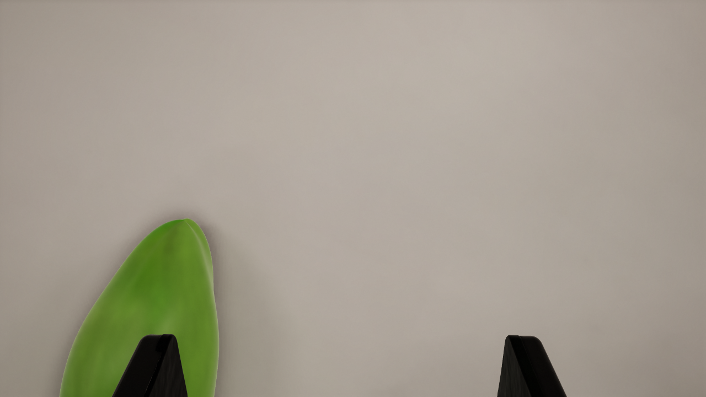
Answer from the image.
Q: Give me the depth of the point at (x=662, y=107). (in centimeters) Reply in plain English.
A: Measured from the camera, the point at (x=662, y=107) is 24.1 cm away.
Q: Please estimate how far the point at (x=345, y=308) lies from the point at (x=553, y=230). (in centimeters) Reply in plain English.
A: A string stretched from the point at (x=345, y=308) to the point at (x=553, y=230) would measure 9.2 cm.
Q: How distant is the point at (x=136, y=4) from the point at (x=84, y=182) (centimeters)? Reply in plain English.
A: Straight-line distance, the point at (x=84, y=182) to the point at (x=136, y=4): 7.4 cm.
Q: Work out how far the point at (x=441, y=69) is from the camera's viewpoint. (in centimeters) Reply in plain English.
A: From the lens, the point at (x=441, y=69) is about 23.4 cm away.
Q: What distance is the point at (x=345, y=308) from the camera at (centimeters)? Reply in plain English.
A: The point at (x=345, y=308) is at a depth of 22.7 cm.
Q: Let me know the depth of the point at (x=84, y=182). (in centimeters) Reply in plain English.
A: The point at (x=84, y=182) has a depth from the camera of 22.0 cm.
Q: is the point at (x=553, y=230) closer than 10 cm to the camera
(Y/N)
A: N.
